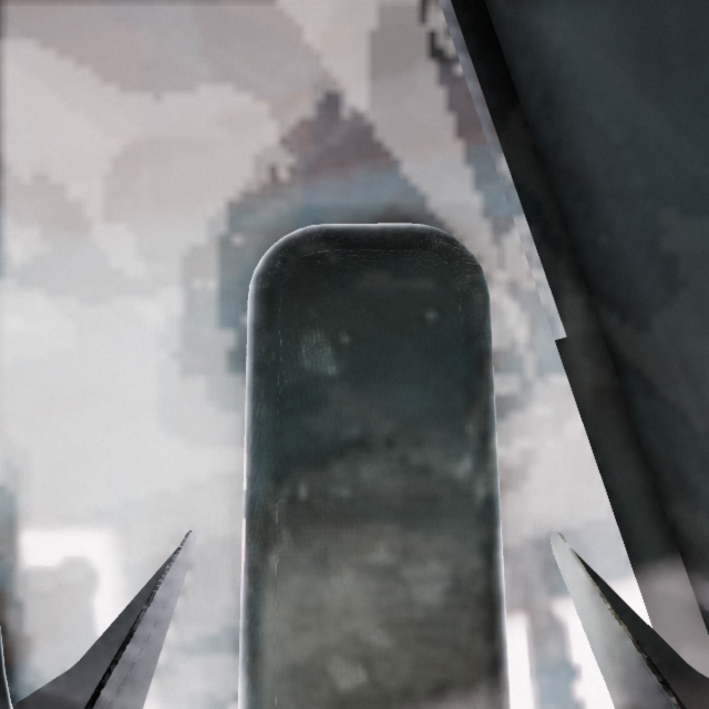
Would the surface at 204,248 be farther from the viewpoint than the black glasses case located at 406,427? Return a boolean.
true

Estimate the distance that separates the black glasses case located at 406,427 and the surface at 644,312. Answer in a sentence.
The distance separating the black glasses case located at 406,427 and the surface at 644,312 is roughly 3.5 inches.

The surface at 9,680 — depth? Answer in a sentence.
The surface at 9,680 has a depth from the camera of 4.3 inches.

Work out how far the surface at 523,398 is from the camera's viewpoint. Answer in a sentence.
The z-distance from the camera to the surface at 523,398 is 4.7 inches.

Q: distance between the surface at 523,398 and the surface at 196,273? Answer in a sentence.
From the surface at 523,398 to the surface at 196,273 it is 4.6 inches.

